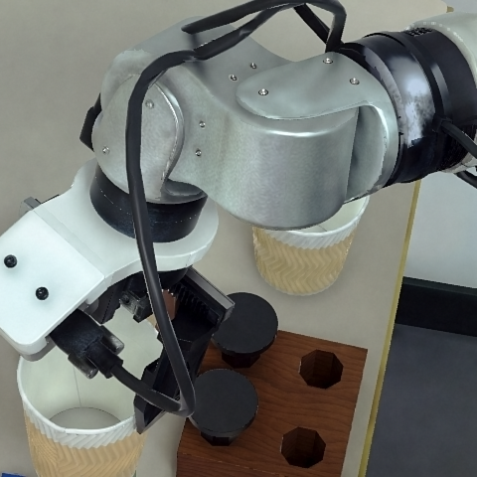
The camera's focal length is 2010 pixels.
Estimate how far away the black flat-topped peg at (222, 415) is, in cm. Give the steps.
Physical span ≈ 4.5 cm
Endpoints: (219, 446), (228, 369)
Apparent span = √((228 − 219)² + (446 − 369)²) = 78 px
Distance from the camera = focal length × physical span / apparent span = 2010 × 4.5 / 78 = 116.0 cm
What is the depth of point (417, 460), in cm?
203.6
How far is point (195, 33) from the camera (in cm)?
81.4
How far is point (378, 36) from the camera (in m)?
0.819
